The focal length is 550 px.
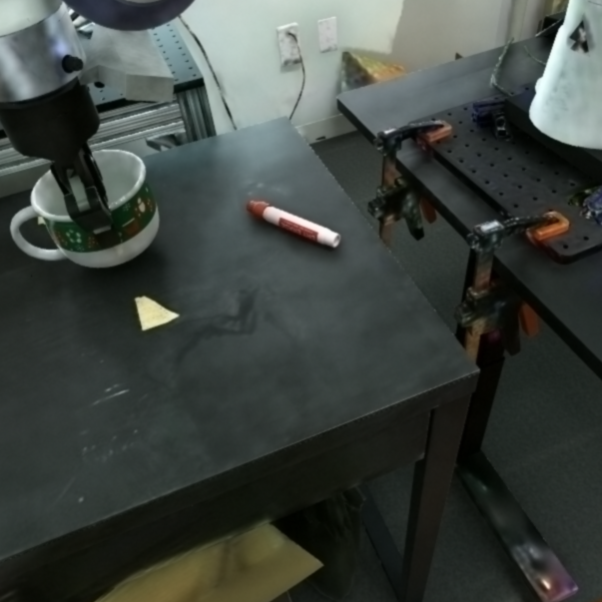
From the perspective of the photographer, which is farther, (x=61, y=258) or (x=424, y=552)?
(x=424, y=552)

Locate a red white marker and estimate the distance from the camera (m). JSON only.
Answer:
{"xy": [329, 238], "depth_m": 0.596}

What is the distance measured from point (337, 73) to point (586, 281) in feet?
5.298

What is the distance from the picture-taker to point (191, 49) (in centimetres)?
170.3

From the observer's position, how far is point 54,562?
451 millimetres

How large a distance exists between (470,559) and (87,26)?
1179mm

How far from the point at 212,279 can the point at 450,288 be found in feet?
3.564

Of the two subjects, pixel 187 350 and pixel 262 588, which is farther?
pixel 262 588

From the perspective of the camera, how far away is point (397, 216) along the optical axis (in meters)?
0.791

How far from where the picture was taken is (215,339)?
0.536 m

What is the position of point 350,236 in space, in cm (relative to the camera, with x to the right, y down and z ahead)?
(5.6, -7.3, 61.8)

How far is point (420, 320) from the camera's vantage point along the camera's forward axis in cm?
52.9

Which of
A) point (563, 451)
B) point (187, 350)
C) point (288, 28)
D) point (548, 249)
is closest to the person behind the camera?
point (187, 350)

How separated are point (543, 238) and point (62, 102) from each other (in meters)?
0.468

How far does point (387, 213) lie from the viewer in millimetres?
775

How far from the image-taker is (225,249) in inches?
24.51

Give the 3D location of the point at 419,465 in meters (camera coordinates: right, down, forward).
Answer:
(0.130, 0.180, 0.616)

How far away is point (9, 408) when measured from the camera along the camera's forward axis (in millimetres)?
504
